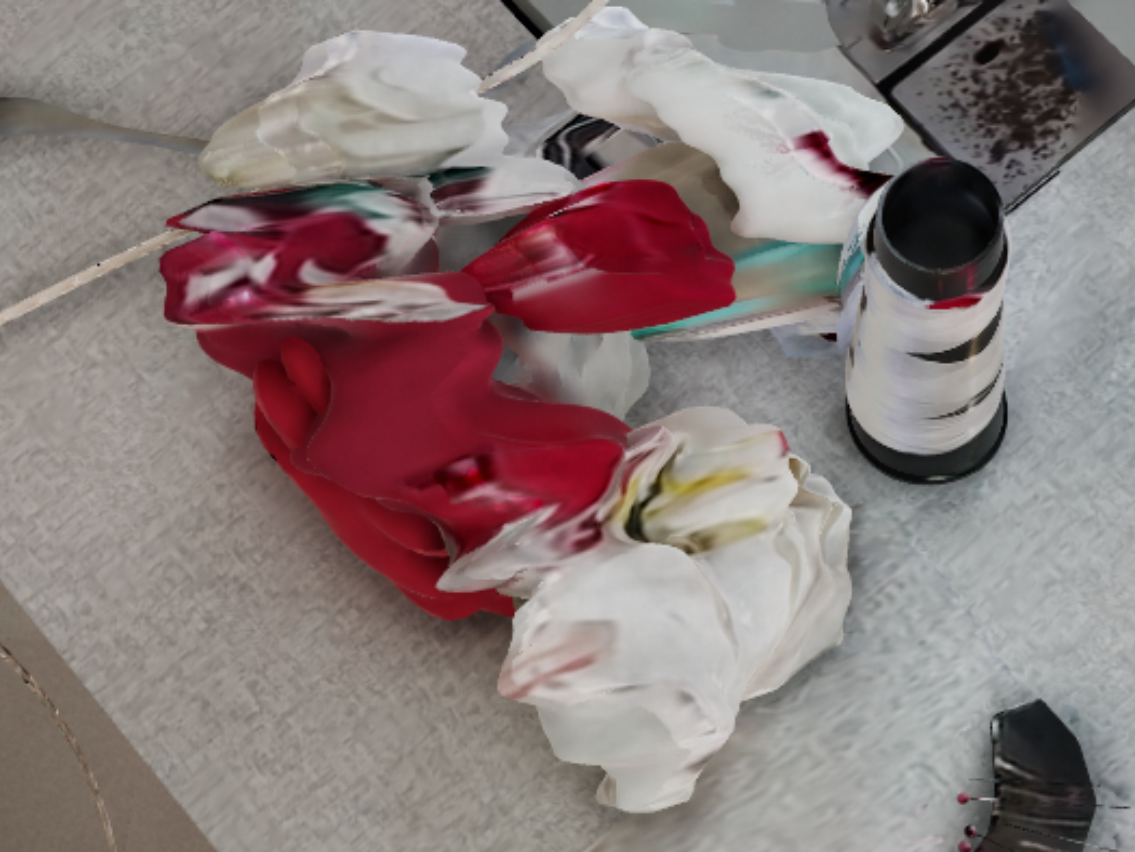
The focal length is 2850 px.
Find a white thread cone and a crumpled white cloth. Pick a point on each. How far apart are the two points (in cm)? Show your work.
White thread cone: pixel (924, 431), depth ≈ 81.0 cm
Crumpled white cloth: pixel (643, 669), depth ≈ 75.0 cm
Difference across the image ≈ 10.4 cm
Depth difference = 81.0 - 75.0 = 6.0 cm
Distance = √(difference across the image² + depth difference²) = √(10.4² + 6.0²) = 12.0 cm
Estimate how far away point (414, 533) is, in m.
0.80
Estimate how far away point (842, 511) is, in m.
0.81
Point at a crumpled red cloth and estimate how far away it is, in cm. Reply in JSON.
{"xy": [359, 286], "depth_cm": 78.8}
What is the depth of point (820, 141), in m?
0.77
